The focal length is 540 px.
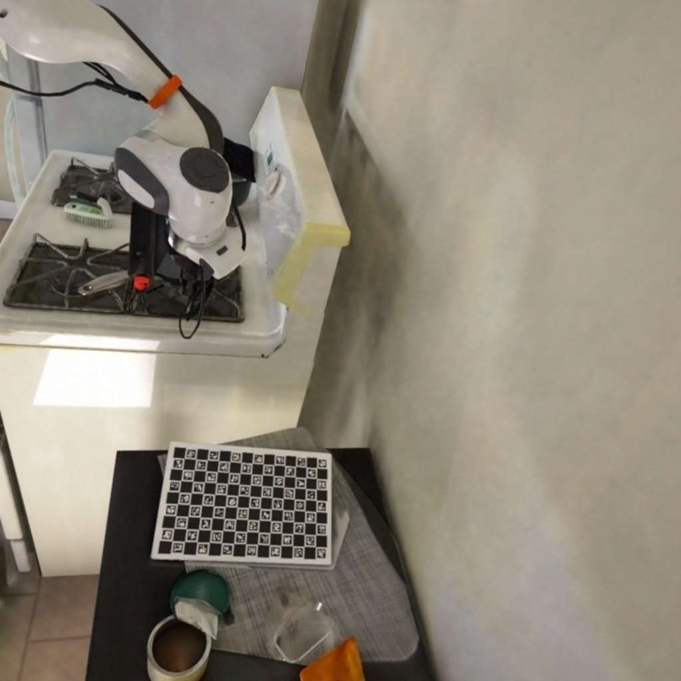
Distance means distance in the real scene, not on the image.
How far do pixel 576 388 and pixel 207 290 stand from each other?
25.27 inches

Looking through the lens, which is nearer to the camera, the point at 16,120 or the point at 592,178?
the point at 592,178

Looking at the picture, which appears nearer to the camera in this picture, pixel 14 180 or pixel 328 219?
pixel 328 219

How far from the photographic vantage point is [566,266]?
61.1cm

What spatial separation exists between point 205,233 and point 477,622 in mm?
683

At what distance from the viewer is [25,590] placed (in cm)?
147.9

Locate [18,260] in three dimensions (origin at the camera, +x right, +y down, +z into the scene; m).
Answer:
(-0.656, -0.164, 1.109)

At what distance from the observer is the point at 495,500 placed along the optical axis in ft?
2.350

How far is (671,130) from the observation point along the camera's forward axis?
487 mm

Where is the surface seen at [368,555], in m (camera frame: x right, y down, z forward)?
(0.050, 0.383, 0.969)

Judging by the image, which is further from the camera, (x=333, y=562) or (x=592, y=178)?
(x=333, y=562)

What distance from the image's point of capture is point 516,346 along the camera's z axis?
69.3 cm

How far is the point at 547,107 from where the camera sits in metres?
0.661

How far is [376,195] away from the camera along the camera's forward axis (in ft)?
4.119

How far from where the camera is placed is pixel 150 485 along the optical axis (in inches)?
38.50

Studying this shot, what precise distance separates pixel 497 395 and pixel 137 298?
0.704 m

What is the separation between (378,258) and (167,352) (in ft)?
1.627

